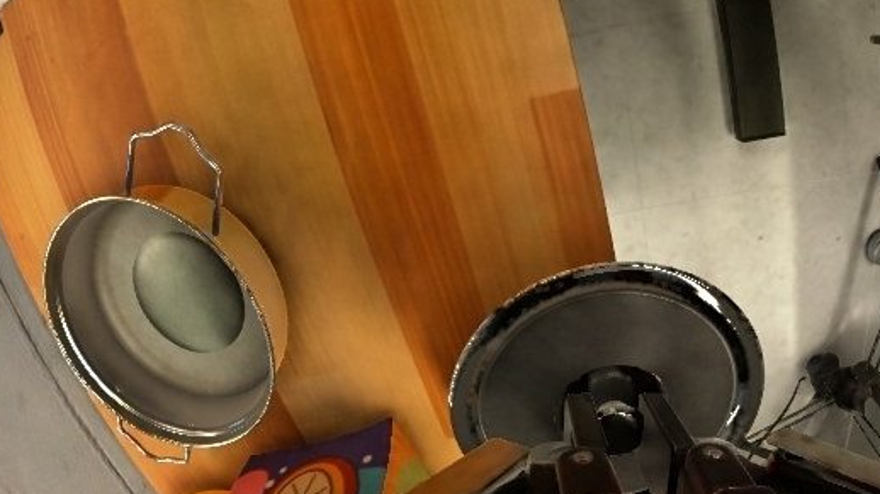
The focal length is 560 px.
Input: Is the small silver pan near 146,325 on the left or right of the gripper as seen in the photo?
Output: Left, judging by the image.
Input: From this vantage point, how far off is the small silver pan near 146,325? A rough figure will do.
Output: Estimated at 19 cm.
